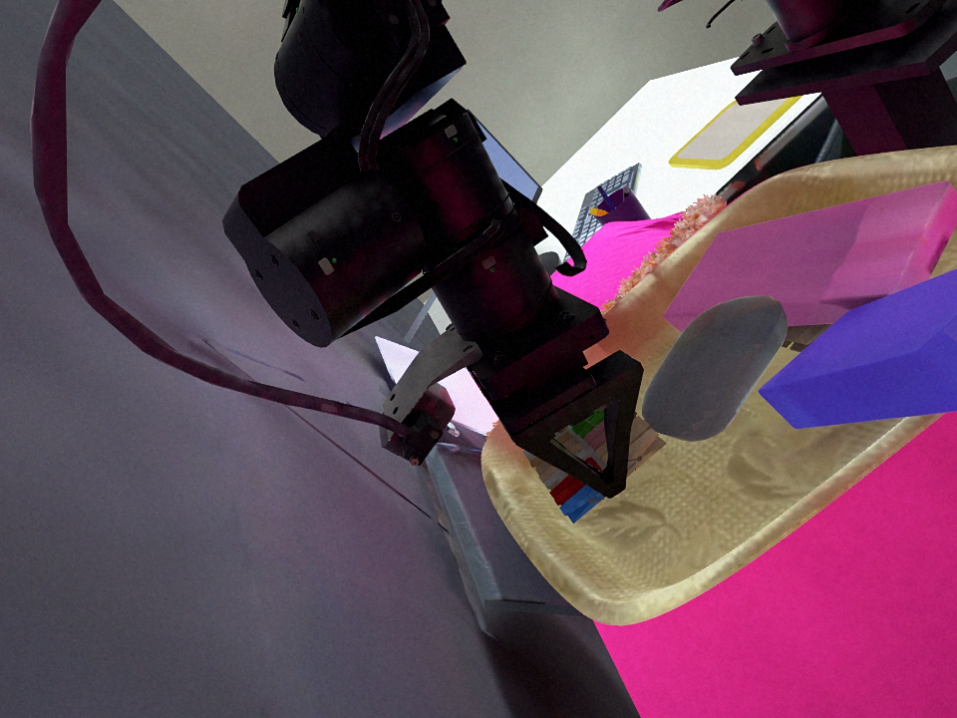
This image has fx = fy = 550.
Work out how long the computer mouse at (726, 365) is. [millimetres]
88
Depth estimate for the computer mouse at (726, 365), please. [millimetres]
280
Let's figure out how wide the computer mouse at (726, 365) is. [millimetres]
51
